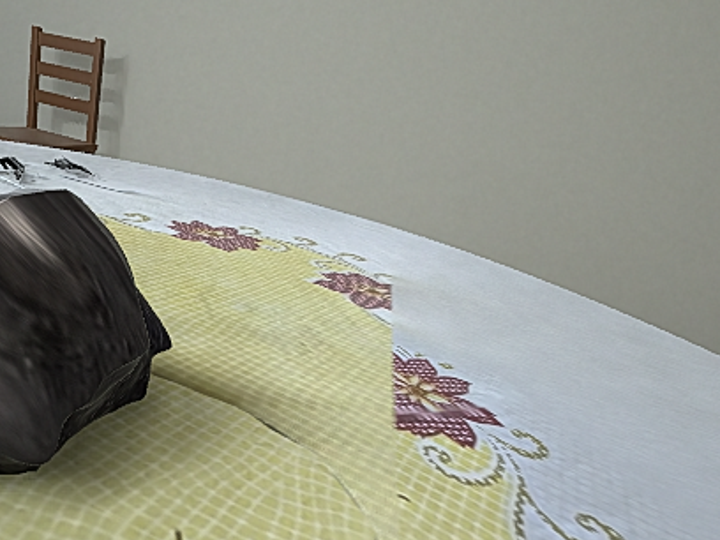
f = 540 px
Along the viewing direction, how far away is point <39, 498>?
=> approximately 118 millimeters
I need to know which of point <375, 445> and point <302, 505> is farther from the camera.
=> point <375, 445>
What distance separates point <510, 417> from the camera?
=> approximately 237 millimeters
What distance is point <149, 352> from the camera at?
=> approximately 162 millimeters
